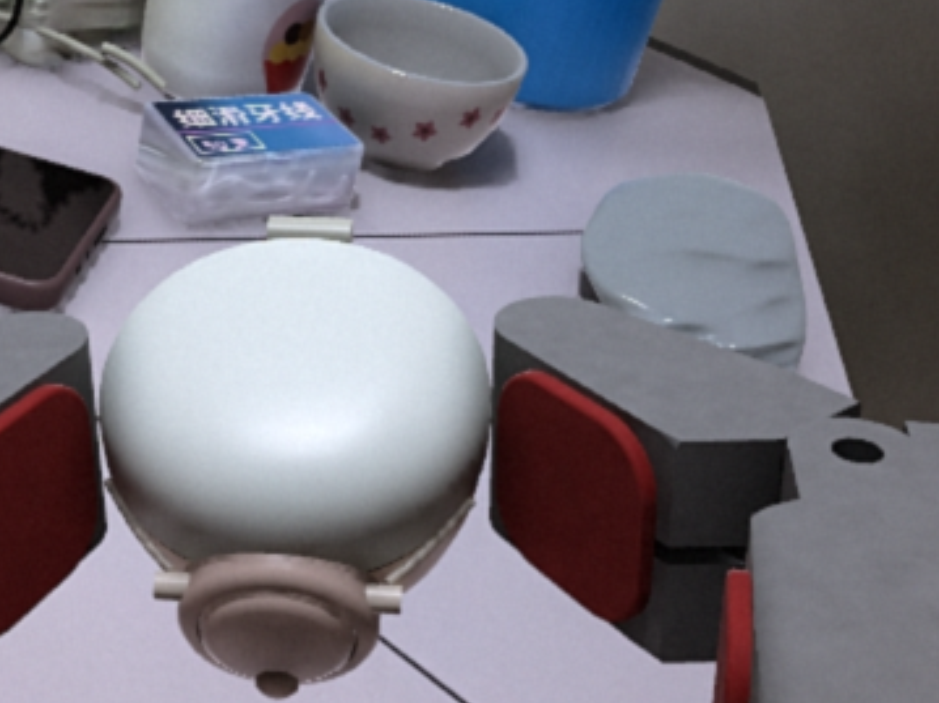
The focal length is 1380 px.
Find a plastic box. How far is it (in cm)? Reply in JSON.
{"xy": [247, 142], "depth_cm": 56.0}
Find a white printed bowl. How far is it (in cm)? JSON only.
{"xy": [451, 77], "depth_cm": 67.4}
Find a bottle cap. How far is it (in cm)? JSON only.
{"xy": [283, 550], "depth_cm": 18.9}
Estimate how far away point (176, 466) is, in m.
0.191
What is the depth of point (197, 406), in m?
0.195
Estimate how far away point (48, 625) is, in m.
0.368
